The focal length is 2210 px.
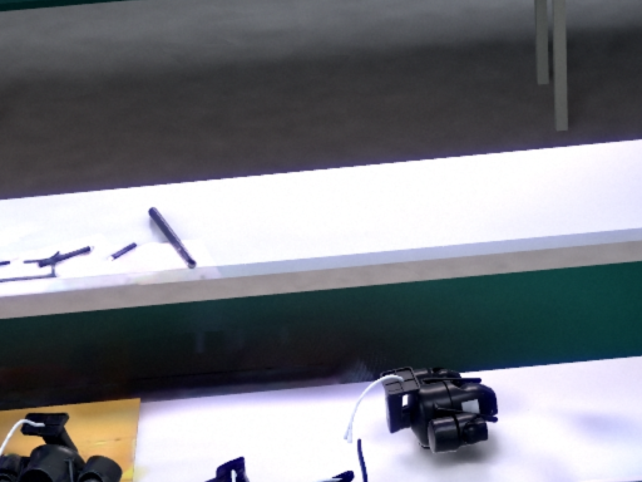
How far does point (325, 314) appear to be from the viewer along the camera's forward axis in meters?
4.558

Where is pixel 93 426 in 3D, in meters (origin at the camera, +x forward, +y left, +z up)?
(4.210, 0.434, -0.353)

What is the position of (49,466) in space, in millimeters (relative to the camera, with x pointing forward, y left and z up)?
(3901, 480, -398)

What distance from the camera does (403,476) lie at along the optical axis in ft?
13.104

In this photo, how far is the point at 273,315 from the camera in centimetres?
456.8

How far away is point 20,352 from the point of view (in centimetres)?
450.3

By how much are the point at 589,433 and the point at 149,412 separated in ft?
2.773

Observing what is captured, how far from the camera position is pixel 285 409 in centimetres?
422.8

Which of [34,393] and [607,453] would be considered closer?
[607,453]

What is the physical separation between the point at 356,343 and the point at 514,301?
1.162 ft

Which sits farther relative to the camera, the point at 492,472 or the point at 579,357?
the point at 579,357

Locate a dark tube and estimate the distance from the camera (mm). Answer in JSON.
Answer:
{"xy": [169, 237], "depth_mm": 3816}

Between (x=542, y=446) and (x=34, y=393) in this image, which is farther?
(x=34, y=393)

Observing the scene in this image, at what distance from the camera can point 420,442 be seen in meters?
4.049

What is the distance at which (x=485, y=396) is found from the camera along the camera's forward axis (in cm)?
403.7

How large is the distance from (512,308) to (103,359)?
84.0cm

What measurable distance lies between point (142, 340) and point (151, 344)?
0.086 ft

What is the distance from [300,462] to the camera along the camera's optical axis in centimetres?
405.8
